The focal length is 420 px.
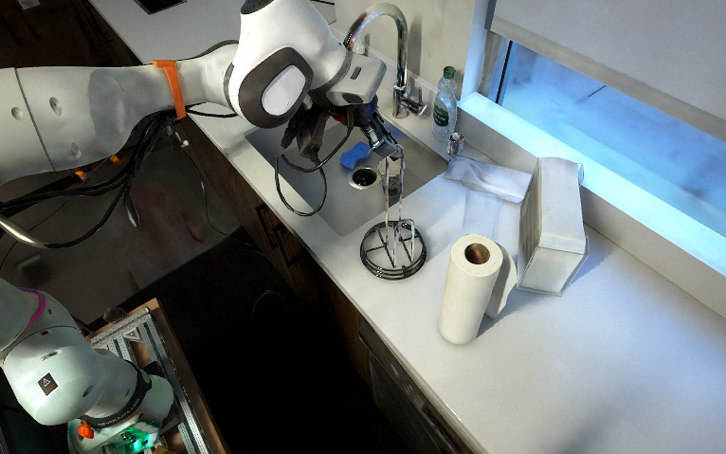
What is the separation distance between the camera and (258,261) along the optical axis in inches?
82.49

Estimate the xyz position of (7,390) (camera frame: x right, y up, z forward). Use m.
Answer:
(-0.783, -0.361, 0.927)

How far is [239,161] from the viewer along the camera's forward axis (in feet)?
4.22

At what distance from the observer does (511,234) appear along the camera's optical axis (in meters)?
1.07

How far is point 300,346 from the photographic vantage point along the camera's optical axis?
1.81m

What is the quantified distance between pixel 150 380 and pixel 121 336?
0.23m

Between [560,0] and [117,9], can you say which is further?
[117,9]

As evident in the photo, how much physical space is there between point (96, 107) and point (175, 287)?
175.0 cm

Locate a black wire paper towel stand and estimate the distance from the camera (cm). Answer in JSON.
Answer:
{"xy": [378, 227], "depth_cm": 108.5}

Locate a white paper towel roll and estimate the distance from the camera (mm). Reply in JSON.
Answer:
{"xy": [486, 272], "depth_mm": 685}

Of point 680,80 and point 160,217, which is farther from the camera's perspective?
point 160,217

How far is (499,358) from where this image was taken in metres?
0.88

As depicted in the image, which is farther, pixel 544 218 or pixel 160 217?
pixel 160 217

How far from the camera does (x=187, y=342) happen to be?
185.4 centimetres

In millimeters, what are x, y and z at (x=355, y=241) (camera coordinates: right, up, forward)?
(-18, -37, 1083)

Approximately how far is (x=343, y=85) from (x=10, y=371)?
2.117ft

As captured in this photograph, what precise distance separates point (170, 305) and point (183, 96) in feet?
5.30

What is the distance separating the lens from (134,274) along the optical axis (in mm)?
2101

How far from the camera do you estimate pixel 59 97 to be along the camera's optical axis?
0.42 m
